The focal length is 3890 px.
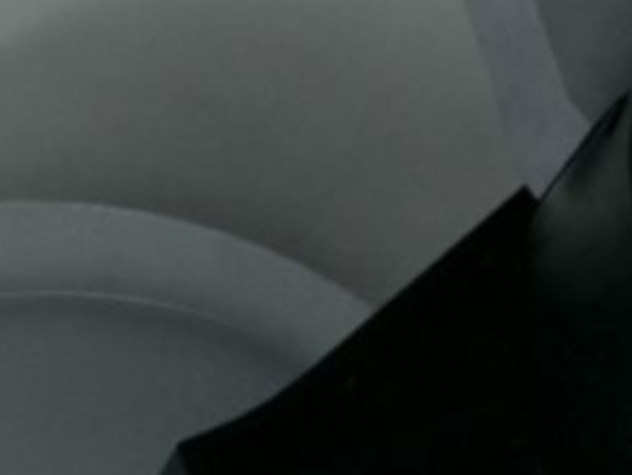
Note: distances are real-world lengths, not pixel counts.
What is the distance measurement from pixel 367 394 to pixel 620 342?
0.126 feet

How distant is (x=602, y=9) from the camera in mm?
448

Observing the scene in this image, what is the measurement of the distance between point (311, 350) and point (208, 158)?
57 mm

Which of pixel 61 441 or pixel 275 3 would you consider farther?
pixel 275 3

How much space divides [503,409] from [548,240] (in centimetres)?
2.2

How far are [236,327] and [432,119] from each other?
0.196 ft

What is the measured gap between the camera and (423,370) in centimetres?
47.1

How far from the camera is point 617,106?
445 mm

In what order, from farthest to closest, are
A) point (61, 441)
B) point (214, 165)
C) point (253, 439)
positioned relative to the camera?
point (214, 165) → point (61, 441) → point (253, 439)

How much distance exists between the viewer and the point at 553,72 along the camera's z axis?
445 mm

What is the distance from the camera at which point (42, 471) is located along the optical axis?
58.8 centimetres

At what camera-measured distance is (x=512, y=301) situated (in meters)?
0.47

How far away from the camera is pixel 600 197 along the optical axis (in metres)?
0.44

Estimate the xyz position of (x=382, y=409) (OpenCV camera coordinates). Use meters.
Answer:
(0.008, 0.020, 0.463)

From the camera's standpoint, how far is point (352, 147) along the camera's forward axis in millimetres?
631

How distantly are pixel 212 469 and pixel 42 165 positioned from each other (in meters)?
0.18

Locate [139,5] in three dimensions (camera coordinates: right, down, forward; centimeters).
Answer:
(-2.9, -3.8, 64.5)

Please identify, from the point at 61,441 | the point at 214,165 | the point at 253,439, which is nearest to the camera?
the point at 253,439

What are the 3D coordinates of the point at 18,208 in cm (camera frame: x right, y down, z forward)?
(-4.5, -0.4, 58.4)

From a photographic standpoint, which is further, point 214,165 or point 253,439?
point 214,165

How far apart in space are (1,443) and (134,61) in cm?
8.1

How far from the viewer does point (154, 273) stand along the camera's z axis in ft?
1.94
